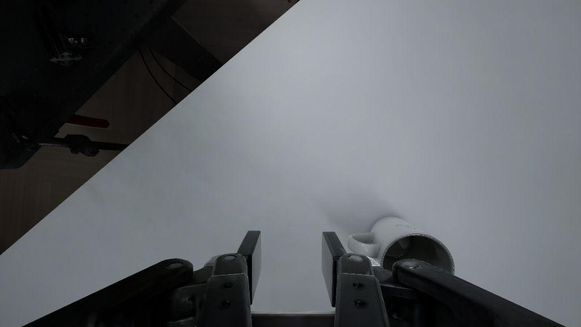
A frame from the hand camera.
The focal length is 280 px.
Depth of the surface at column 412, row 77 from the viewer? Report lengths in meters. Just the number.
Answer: 0.449
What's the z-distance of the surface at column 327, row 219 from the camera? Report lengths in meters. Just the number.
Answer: 0.472
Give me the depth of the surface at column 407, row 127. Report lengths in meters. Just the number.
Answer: 0.453
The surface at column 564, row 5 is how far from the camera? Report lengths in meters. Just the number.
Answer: 0.422
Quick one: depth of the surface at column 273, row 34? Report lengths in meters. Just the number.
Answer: 0.473
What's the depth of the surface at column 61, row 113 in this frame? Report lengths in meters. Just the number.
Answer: 0.462
